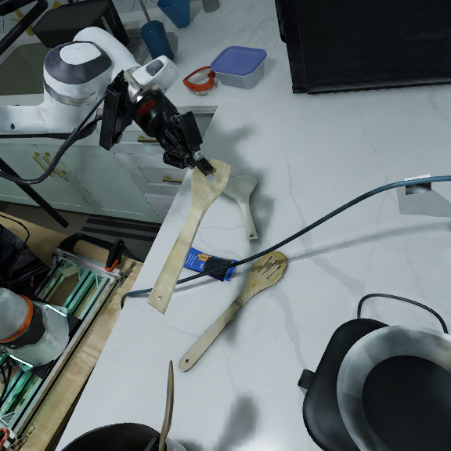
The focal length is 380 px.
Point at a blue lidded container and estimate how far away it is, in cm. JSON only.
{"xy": [247, 80], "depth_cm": 108.5}
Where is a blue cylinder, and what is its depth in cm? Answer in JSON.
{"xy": [156, 36], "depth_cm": 127.3}
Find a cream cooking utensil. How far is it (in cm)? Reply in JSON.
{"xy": [239, 188], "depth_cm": 88.1}
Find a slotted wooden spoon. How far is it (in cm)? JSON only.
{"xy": [207, 337], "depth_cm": 72.1}
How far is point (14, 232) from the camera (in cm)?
139.2
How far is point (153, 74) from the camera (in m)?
0.666
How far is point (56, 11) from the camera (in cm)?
131.4
